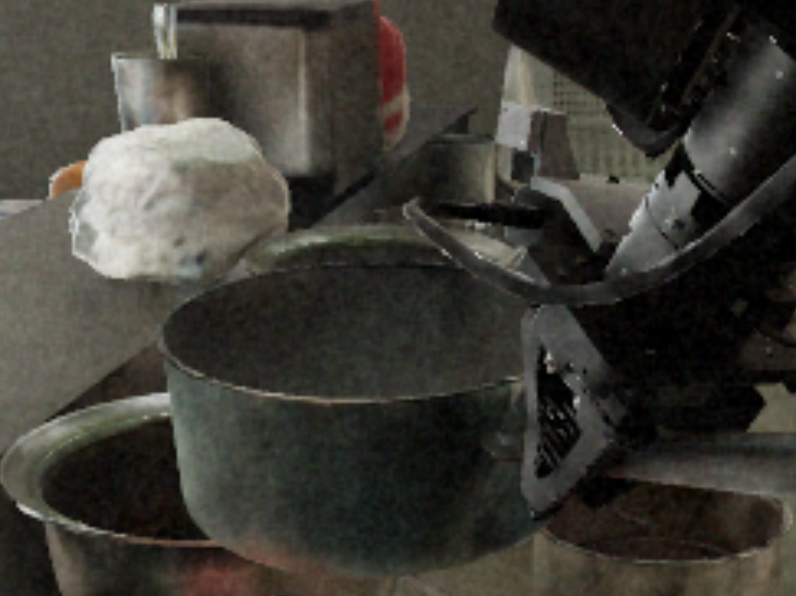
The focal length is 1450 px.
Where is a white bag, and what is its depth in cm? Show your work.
Position in the image: (171, 198)
Endpoints: (76, 201), (287, 201)
Apparent size = 287 - 76 = 211 px
True size ~ 20.5 cm
Distance = focal length * true size / apparent size = 1450 * 20.5 / 211 = 140.9 cm
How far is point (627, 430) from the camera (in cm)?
50.1
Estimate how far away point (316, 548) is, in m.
0.596
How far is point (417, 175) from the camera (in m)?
2.213
